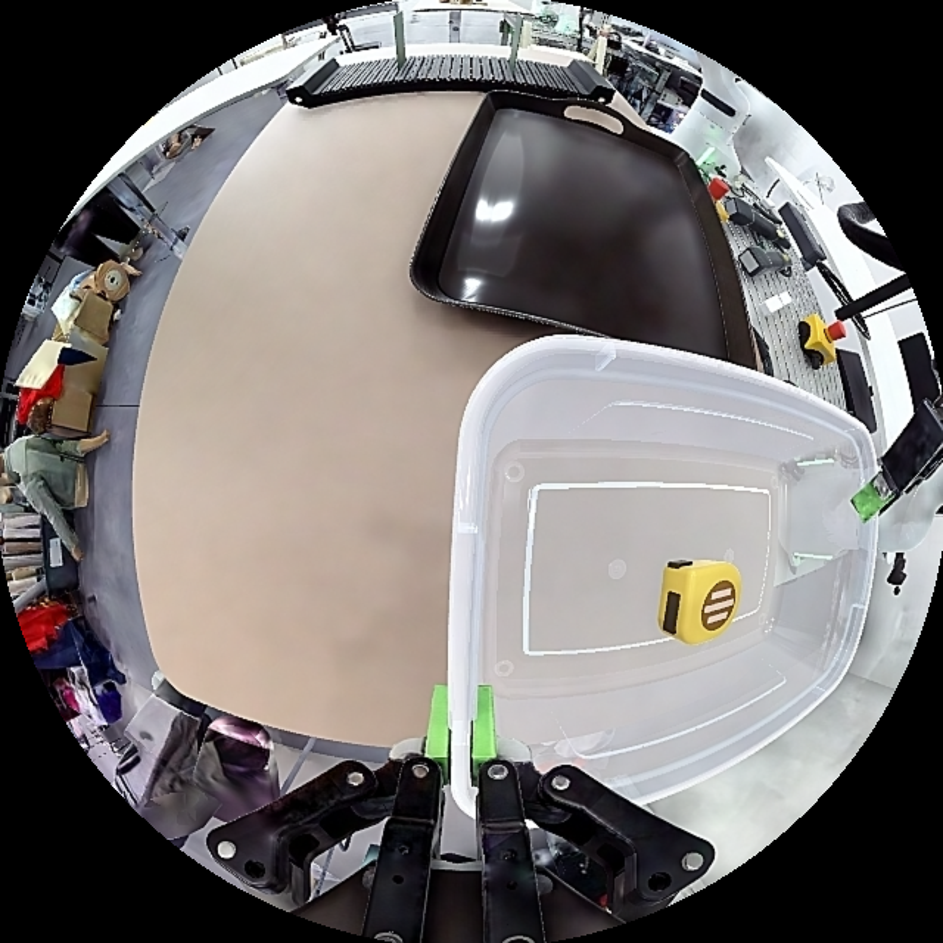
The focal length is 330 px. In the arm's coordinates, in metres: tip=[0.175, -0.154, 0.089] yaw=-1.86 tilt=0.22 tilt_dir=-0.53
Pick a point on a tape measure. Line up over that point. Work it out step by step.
Tape measure: at (700, 585)
Where the gripper would land: (458, 628)
Error right in the image ≈ 0.152 m
Error up in the image ≈ 0.026 m
Image right, in the arm's axes = (cos(yaw), sin(yaw)) = (cos(-1.86), sin(-1.86)) = (-0.285, -0.958)
Image up, in the arm's axes = (-sin(yaw), cos(yaw)) = (0.958, -0.285)
Move = error right * image right + error up * image up = 0.152 * (-0.285, -0.958) + 0.026 * (0.958, -0.285) = (-0.018, -0.153) m
Goal = tip + move = (0.175, -0.154) + (-0.018, -0.153) = (0.157, -0.307) m
Length of the move = sqrt((-0.018)^2 + (-0.153)^2) = 0.154 m
Lined up to begin with (within 0.02 m)? 0.154 >= 0.02, so no
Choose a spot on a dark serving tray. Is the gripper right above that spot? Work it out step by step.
Dark serving tray: at (668, 255)
Where the gripper would land: (458, 628)
Error right in the image ≈ 0.191 m
Error up in the image ≈ 0.302 m
Image right, in the arm's axes = (cos(yaw), sin(yaw)) = (cos(-1.86), sin(-1.86)) = (-0.285, -0.958)
Image up, in the arm's axes = (-sin(yaw), cos(yaw)) = (0.958, -0.285)
Move = error right * image right + error up * image up = 0.191 * (-0.285, -0.958) + 0.302 * (0.958, -0.285) = (0.235, -0.269) m
Goal = tip + move = (0.175, -0.154) + (0.235, -0.269) = (0.410, -0.423) m
Length of the move = sqrt(0.235^2 + (-0.269)^2) = 0.357 m
Lined up (within 0.02 m)? 0.357 >= 0.02, so no
